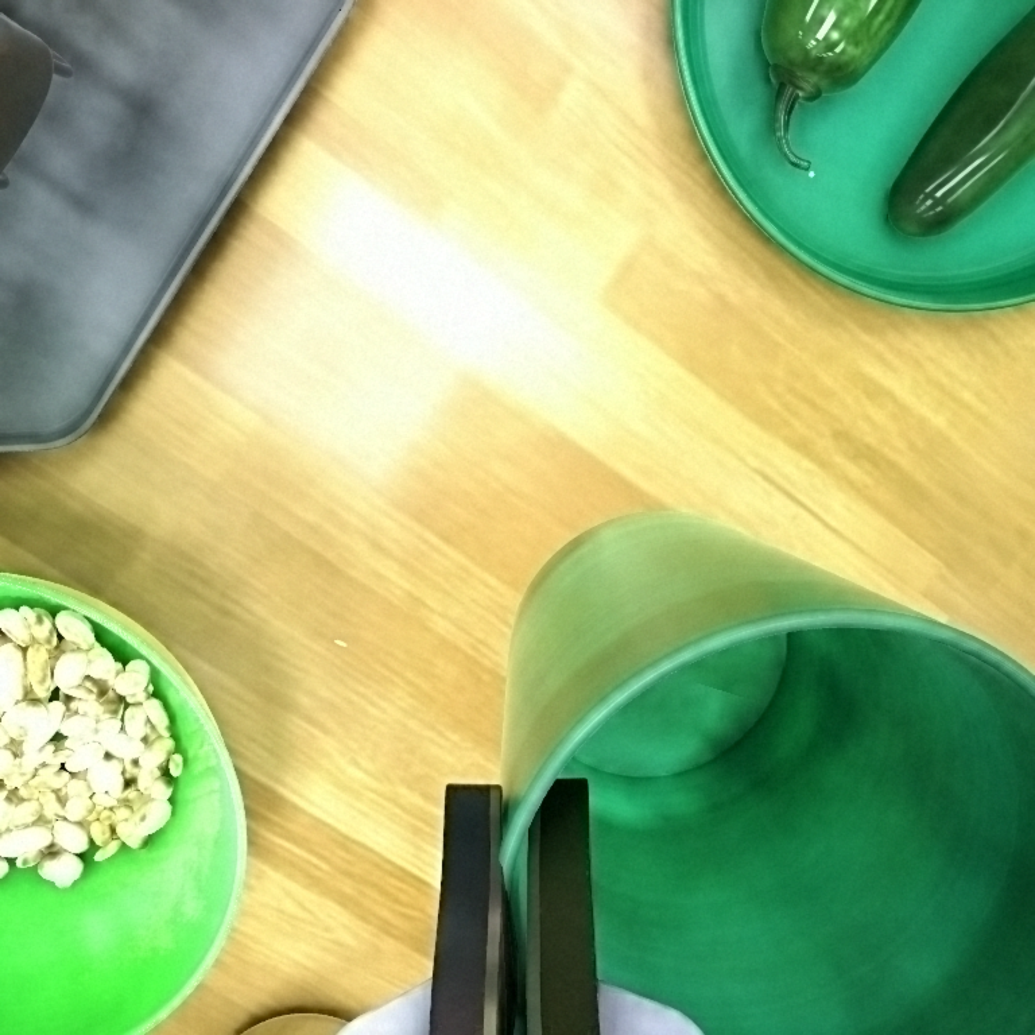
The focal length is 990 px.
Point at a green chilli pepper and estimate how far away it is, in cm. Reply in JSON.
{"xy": [806, 43], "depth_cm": 27.1}
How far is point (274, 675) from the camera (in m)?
0.340
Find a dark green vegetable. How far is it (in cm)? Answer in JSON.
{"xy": [975, 134], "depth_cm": 29.2}
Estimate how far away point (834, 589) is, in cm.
11.8
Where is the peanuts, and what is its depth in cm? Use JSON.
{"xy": [27, 763], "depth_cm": 31.5}
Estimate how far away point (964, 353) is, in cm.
33.1
